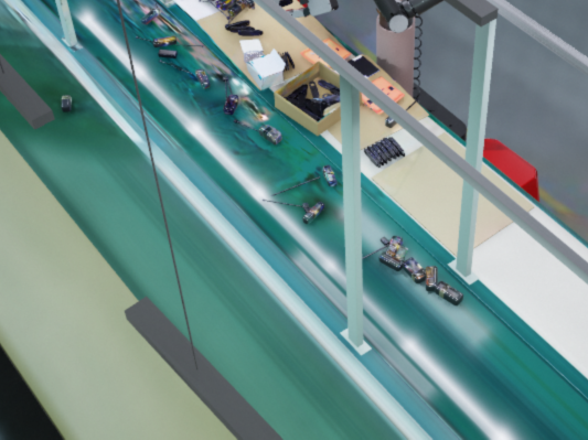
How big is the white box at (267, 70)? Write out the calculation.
Actual size: about 15.0 cm
Edges: (252, 78), (284, 62)
Size in pixels = sqrt((284 - 252)^2 + (78 - 62)^2) = 36 px
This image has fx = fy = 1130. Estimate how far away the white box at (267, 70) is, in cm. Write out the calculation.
Depth = focal length * actual size / size in pixels = 1130 * 15.0 / 36 = 470.8 cm
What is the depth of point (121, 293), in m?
3.88
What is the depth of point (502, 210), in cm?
250.3
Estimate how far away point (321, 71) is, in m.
4.51
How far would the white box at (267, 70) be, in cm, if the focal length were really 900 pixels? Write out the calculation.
Depth = focal length * actual size / size in pixels = 900 * 15.0 / 36 = 375.0 cm
